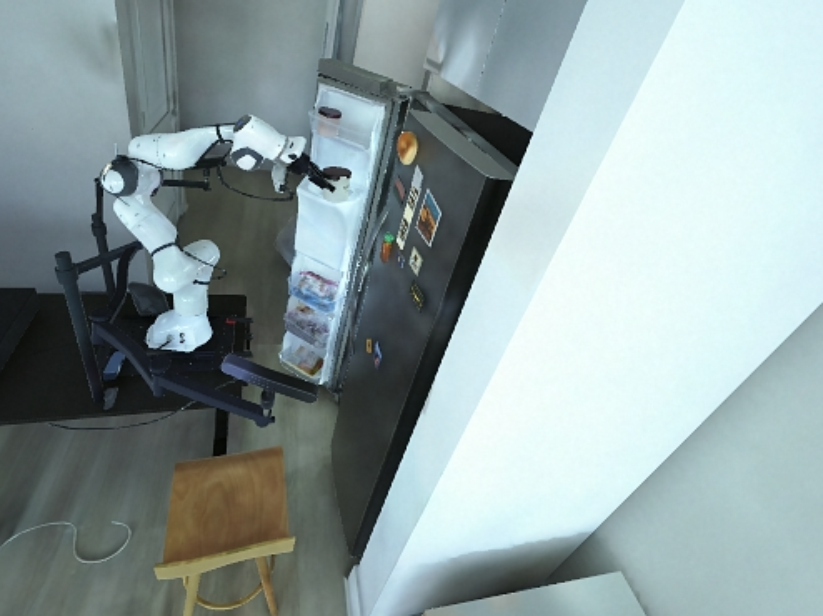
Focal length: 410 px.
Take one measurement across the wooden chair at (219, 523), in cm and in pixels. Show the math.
Physical size ≈ 53.1 cm
Edge pixels: (211, 457), (231, 609)
Size in the image = sqrt((231 - 211)^2 + (609 - 457)^2) = 153 px
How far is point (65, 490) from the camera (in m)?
1.735
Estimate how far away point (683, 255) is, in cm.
70.2
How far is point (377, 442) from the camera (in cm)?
138.0
